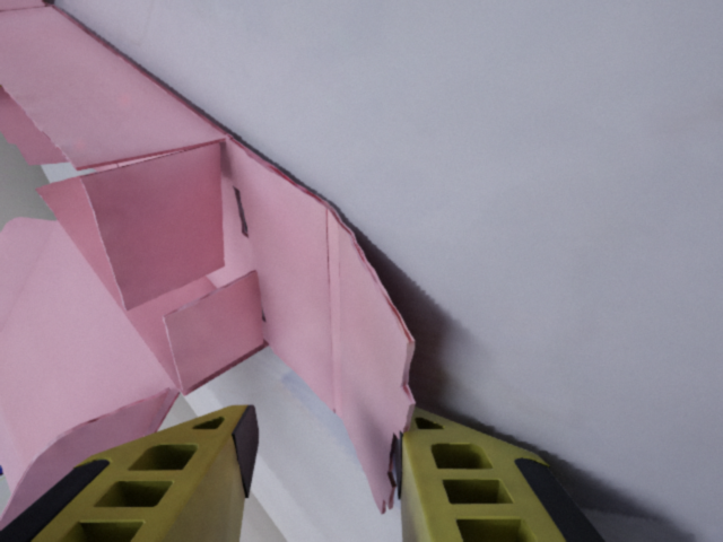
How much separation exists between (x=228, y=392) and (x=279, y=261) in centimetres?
24.4

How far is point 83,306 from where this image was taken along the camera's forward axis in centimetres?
22.6

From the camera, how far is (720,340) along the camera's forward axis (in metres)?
0.058

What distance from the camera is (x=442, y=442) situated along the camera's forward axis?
0.320 feet

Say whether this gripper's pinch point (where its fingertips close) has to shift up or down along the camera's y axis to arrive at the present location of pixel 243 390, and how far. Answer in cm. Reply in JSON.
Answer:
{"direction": "down", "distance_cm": 4.1}

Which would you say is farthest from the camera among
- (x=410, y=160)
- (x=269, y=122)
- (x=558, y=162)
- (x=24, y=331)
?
(x=24, y=331)

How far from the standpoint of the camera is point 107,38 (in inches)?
7.03

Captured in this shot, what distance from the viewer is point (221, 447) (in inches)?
3.80

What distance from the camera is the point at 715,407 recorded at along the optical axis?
62mm

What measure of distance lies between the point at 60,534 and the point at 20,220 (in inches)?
10.04

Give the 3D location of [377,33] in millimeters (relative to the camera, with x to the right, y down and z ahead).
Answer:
(3, -39, 76)

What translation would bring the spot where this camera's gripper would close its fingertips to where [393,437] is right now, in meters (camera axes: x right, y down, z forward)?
(0.018, 0.002, -0.011)

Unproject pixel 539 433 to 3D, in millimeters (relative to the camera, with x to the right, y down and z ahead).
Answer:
(36, 33, 94)

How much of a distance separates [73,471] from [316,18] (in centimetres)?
9.6

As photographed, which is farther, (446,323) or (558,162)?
(446,323)

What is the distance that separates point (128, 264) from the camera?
0.130 metres

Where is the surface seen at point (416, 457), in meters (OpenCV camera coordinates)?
(0.011, 0.037, 0.091)

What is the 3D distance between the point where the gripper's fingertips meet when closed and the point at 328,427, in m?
0.084

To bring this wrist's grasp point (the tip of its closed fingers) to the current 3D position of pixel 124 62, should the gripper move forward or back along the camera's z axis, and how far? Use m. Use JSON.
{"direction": "forward", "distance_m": 0.041}

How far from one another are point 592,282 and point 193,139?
0.106m

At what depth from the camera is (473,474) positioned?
0.280ft

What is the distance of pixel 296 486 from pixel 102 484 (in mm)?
270

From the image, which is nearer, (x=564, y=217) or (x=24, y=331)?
(x=564, y=217)

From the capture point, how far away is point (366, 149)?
0.092 meters

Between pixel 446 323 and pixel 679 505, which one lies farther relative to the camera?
pixel 446 323

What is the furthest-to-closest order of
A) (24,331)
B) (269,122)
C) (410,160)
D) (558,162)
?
(24,331)
(269,122)
(410,160)
(558,162)

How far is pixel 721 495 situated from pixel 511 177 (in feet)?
0.184
